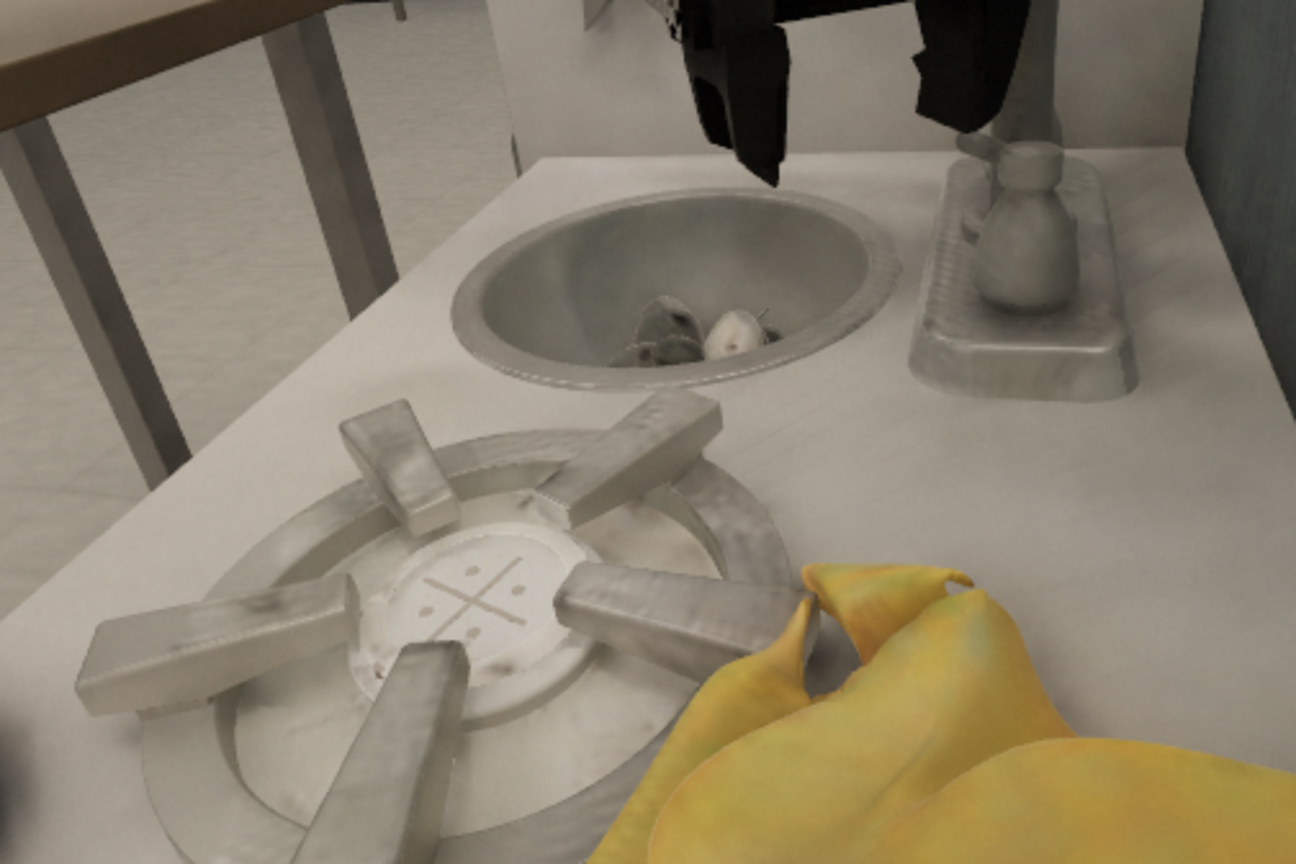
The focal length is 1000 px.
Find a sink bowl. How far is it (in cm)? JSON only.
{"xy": [677, 245], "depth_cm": 43.0}
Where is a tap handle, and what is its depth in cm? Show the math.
Position in the image: (1032, 276)
Edge pixels: (1011, 144), (1031, 315)
Size in the image = sqrt((1031 - 1011)**2 + (315 - 144)**2) = 172 px
True size ~ 4.7 cm
Distance = focal length * true size / size in the image = 1000 * 4.7 / 172 = 27.3 cm
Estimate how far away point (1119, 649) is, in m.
0.19
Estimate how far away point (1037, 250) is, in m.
0.27
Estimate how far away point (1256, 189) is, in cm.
30.0
